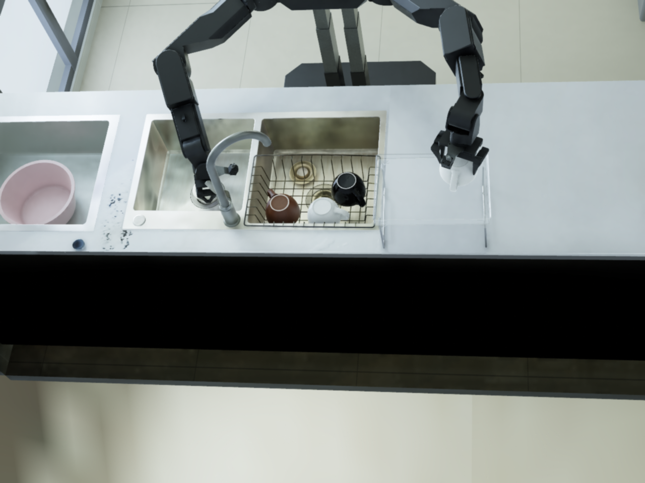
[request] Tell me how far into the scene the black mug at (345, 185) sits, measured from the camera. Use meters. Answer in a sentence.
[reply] The black mug at (345, 185) sits 2.80 m from the camera.
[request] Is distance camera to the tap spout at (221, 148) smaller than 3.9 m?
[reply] Yep.
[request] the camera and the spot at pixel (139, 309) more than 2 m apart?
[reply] Yep.
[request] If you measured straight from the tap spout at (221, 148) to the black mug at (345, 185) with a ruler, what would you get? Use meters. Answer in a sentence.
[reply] The tap spout at (221, 148) and the black mug at (345, 185) are 0.47 m apart.
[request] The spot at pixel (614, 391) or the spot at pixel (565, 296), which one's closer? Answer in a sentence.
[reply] Between the spot at pixel (565, 296) and the spot at pixel (614, 391), the one more in the foreground is the spot at pixel (565, 296).
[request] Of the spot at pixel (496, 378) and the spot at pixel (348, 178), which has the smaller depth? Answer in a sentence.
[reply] In the comparison between the spot at pixel (496, 378) and the spot at pixel (348, 178), the closer to the camera is the spot at pixel (348, 178).
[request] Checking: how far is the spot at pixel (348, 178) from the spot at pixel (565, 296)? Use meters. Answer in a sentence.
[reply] The distance from the spot at pixel (348, 178) to the spot at pixel (565, 296) is 0.74 m.
